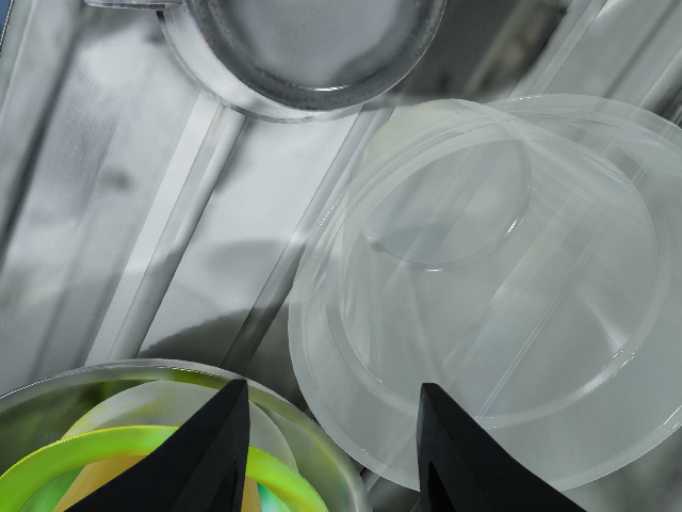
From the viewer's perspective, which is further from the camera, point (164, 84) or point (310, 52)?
point (164, 84)

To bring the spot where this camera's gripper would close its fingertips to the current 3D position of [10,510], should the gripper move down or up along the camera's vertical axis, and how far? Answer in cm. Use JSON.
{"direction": "down", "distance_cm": 6.3}

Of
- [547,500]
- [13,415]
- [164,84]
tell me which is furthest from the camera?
[13,415]

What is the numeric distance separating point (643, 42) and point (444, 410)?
18.9 cm

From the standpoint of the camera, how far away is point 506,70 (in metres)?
0.217

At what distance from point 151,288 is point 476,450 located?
195 millimetres

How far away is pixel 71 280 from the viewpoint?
237mm

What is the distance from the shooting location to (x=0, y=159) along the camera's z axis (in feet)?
0.692

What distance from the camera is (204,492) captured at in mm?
79

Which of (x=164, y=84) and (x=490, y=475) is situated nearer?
(x=490, y=475)

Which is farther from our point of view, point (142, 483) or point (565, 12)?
point (565, 12)

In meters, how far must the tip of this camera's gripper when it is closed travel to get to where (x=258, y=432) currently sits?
0.130

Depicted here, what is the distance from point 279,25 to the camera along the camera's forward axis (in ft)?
0.475

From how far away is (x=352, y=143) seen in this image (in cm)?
22.4

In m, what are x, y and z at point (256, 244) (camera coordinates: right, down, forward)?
(-0.036, -0.005, 0.243)

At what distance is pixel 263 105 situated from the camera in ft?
0.591

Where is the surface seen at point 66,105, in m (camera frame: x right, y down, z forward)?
(-0.098, -0.054, 0.204)

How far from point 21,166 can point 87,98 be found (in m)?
0.038

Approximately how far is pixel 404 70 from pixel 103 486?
125 millimetres

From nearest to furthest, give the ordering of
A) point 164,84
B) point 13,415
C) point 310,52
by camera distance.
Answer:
point 310,52
point 164,84
point 13,415

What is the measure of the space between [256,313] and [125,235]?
65 millimetres

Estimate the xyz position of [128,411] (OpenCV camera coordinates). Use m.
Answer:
(-0.083, 0.060, 0.222)

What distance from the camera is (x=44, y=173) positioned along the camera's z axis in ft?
0.704

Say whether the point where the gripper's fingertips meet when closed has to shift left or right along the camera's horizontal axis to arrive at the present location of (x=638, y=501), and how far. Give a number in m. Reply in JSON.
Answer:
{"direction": "right", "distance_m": 0.083}

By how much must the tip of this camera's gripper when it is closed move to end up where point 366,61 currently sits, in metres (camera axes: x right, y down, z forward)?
(0.008, -0.082, 0.038)

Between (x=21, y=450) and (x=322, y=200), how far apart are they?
0.573 ft

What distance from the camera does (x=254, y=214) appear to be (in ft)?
0.775
